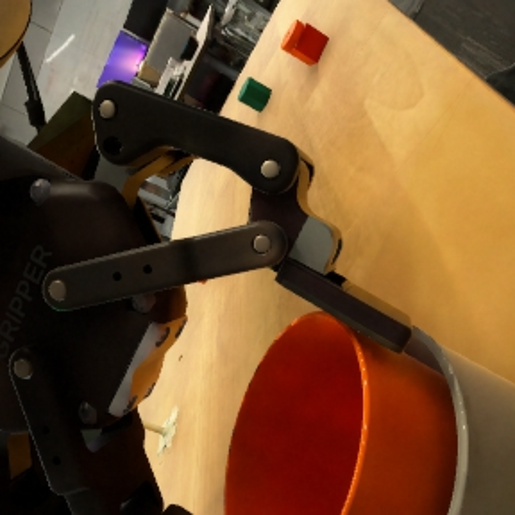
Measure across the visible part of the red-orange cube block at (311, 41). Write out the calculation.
Real size ≈ 3.8 cm
Edge pixels: (302, 61), (317, 30)
Apparent size = √((317 - 302)² + (61 - 30)²) = 34 px
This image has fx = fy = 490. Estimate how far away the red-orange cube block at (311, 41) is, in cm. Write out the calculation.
Depth = focal length × real size / apparent size = 490 × 3.8 / 34 = 54.8 cm
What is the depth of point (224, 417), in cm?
41.2
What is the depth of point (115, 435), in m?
0.15
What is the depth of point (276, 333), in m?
0.39
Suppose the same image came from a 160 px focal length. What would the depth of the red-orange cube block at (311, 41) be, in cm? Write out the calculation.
Depth = focal length × real size / apparent size = 160 × 3.8 / 34 = 17.9 cm
